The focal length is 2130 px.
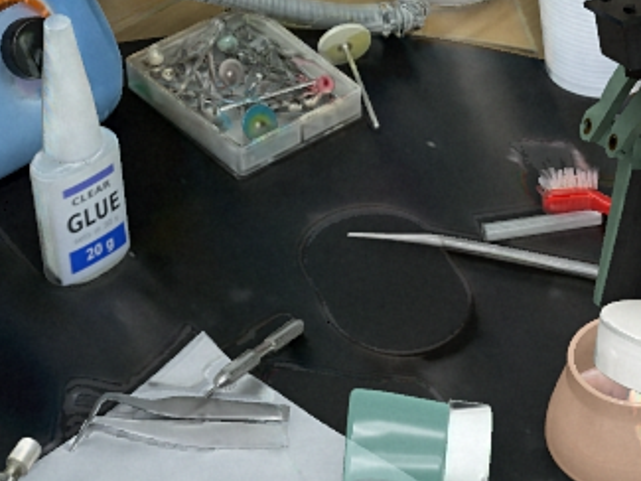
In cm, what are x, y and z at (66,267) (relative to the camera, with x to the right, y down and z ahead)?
(-10.4, 1.1, 87.7)

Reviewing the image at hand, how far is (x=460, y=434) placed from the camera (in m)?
0.763

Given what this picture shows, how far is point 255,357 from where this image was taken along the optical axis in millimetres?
841

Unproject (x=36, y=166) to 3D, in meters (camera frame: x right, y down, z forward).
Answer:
(-0.113, -0.029, 0.850)

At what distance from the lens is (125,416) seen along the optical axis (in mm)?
825

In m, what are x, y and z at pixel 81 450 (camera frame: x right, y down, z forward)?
(-0.090, 0.079, 0.813)

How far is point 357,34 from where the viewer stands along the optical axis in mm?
987

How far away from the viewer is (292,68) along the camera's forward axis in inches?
38.80

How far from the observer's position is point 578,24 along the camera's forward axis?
0.945m

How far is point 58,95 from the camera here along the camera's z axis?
83.0cm

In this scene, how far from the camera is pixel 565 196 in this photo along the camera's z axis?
89.6 cm

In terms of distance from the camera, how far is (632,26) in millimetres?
649
